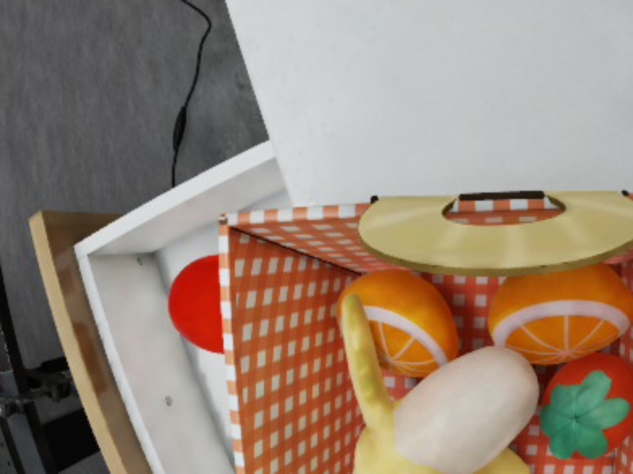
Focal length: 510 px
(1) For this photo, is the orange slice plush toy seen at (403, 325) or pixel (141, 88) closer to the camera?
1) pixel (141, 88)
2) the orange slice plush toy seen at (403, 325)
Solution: 2
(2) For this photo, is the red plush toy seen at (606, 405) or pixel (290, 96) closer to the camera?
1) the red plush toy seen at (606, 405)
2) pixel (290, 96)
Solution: 1
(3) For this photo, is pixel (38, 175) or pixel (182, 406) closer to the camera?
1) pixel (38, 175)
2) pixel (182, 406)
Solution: 2
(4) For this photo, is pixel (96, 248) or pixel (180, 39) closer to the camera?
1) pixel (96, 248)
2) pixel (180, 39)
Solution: 1
